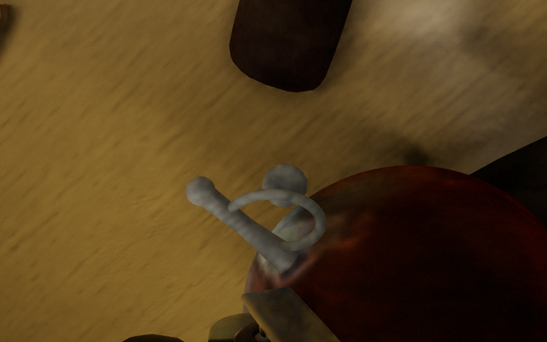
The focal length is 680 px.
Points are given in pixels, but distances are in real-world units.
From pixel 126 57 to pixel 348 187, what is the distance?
87 mm

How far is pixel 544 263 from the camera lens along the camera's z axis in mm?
127

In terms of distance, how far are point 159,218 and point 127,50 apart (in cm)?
5.2

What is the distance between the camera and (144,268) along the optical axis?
0.217 m

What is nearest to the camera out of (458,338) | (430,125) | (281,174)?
(458,338)

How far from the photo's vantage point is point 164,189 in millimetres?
210

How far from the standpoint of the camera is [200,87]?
7.94 inches

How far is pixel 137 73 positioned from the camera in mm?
201

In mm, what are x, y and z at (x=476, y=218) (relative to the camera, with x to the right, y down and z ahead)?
(39, 9, 129)

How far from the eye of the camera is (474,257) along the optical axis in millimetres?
123

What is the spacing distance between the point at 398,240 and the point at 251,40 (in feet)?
0.249

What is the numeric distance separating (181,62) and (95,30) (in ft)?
0.085

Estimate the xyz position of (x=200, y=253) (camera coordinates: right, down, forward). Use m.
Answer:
(-0.023, 0.026, 0.216)

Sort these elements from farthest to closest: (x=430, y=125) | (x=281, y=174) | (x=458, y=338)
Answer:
(x=430, y=125) > (x=281, y=174) > (x=458, y=338)

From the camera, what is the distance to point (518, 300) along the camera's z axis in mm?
121

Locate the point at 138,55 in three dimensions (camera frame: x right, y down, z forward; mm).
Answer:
(-39, -34, 199)

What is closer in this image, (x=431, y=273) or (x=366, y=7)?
(x=431, y=273)

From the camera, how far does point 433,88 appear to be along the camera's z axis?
202mm

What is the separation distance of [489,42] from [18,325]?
0.173 m

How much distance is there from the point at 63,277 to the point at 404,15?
133 mm

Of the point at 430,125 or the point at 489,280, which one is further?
the point at 430,125

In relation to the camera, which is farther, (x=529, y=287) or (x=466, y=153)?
(x=466, y=153)

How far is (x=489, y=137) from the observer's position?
206 millimetres
